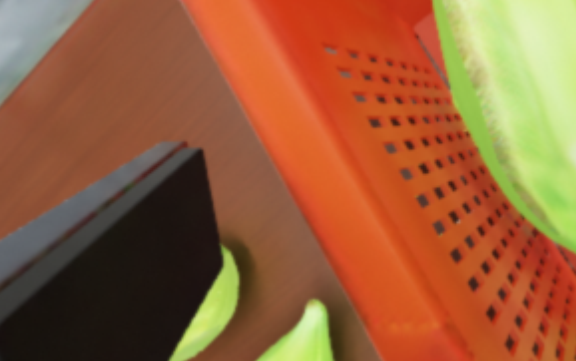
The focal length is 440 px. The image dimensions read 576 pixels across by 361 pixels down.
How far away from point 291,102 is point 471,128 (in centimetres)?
8.0

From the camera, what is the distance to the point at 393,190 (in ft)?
0.311

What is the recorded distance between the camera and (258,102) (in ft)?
0.327

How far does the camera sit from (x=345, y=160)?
9.1cm

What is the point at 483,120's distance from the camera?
0.134 metres

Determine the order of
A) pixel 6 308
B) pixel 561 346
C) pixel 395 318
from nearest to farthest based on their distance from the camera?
1. pixel 6 308
2. pixel 395 318
3. pixel 561 346

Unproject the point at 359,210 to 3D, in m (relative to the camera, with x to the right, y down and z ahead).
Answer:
(0.015, 0.006, 0.090)

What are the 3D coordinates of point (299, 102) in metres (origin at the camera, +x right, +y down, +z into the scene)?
(0.003, -0.017, 0.095)

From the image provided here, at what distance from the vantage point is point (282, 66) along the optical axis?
0.317ft

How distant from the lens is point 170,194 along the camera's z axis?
64 mm

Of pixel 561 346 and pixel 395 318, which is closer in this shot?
pixel 395 318

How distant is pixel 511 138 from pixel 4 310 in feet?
0.418

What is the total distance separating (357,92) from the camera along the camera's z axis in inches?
4.31

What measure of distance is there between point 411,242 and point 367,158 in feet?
0.067

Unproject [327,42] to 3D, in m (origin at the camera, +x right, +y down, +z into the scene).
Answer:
(0.011, -0.036, 0.112)

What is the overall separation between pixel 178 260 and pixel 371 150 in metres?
0.050

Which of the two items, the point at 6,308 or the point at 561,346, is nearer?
the point at 6,308

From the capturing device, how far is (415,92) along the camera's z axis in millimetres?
138

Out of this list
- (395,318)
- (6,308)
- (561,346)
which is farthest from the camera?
(561,346)

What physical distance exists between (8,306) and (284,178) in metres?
0.062

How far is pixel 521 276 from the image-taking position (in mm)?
118
